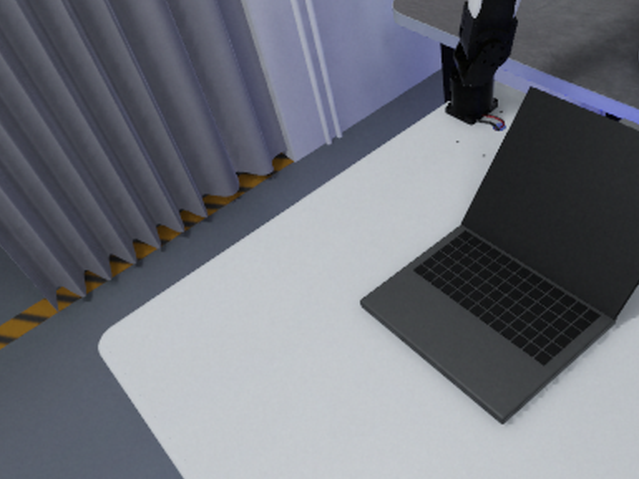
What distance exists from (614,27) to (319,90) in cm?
117.7

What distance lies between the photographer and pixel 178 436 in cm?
67.5

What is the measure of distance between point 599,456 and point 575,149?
32.5 centimetres

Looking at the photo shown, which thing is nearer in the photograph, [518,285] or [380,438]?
[380,438]

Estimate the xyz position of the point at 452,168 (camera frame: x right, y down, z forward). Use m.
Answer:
(0.185, -0.097, 0.897)

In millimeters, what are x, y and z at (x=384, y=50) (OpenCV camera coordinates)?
(220, -635, 2231)

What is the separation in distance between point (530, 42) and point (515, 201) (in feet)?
1.461

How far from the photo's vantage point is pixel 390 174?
0.913m

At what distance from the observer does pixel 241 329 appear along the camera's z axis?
76.5 centimetres

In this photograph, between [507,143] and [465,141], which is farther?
[465,141]

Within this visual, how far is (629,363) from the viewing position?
0.633m

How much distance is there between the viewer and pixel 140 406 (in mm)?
714

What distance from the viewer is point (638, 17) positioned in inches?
41.65

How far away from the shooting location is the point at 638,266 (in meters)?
0.644

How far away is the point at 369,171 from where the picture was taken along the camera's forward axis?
3.043 ft

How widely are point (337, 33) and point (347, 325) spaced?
153.7 cm

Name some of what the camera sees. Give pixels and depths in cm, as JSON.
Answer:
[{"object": "laptop", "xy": [477, 307], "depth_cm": 70.1}]

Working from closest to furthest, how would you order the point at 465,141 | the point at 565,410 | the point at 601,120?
1. the point at 565,410
2. the point at 601,120
3. the point at 465,141
